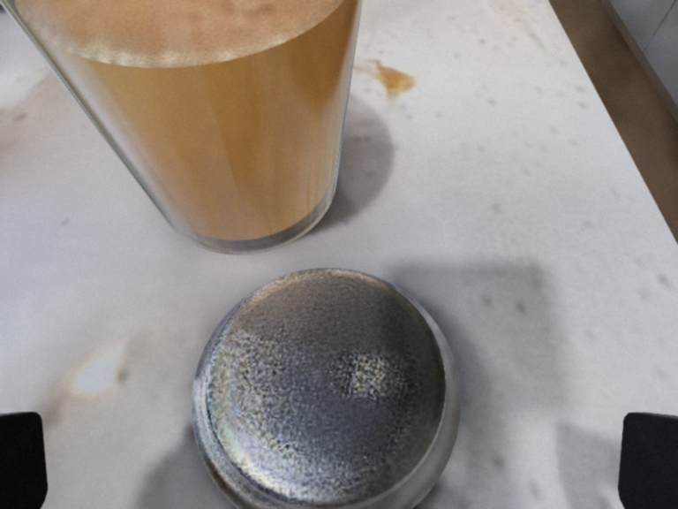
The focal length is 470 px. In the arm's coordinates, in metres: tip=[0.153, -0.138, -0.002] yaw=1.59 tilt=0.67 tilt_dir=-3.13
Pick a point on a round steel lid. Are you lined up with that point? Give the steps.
Round steel lid: pixel (341, 432)
Where the gripper would land if lowered vertically: (334, 475)
Gap right in the image ≈ 0.001 m
Gap up in the image ≈ 0.009 m
Image right, in the arm's axes = (cos(yaw), sin(yaw)) = (cos(1.59), sin(1.59)) = (-0.019, 1.000)
Image up, in the arm's axes = (-sin(yaw), cos(yaw)) = (-1.000, -0.019)
Move = gap right × image right + gap up × image up = 0.001 × (-0.019, 1.000) + 0.009 × (-1.000, -0.019) = (-0.009, 0.001) m
Target = tip + move = (0.153, -0.138) + (-0.009, 0.001) = (0.144, -0.137) m
Length of the move = √((-0.009)² + 0.001²) = 0.009 m
Lined up (within 0.02 m)? 0.009 < 0.02, so yes
